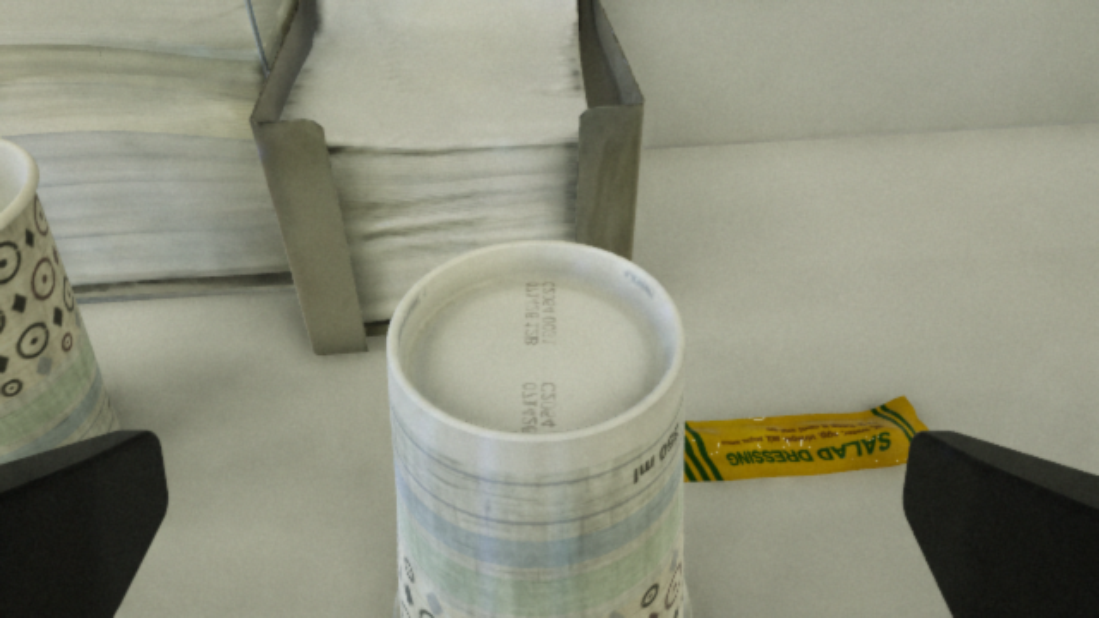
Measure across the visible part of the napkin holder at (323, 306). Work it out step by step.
Real span ~ 12.9 cm
Edge pixels: (279, 48), (351, 353)
Span in the image = sqrt((351 - 279)**2 + (353 - 48)**2) = 313 px
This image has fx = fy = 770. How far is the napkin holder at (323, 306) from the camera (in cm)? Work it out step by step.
Depth = focal length * real span / span in the image = 770 * 12.9 / 313 = 31.7 cm
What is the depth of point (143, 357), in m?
0.338
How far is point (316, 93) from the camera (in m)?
0.316
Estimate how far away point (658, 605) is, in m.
0.181
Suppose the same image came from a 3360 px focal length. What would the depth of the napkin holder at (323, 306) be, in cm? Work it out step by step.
Depth = focal length * real span / span in the image = 3360 * 12.9 / 313 = 138.5 cm
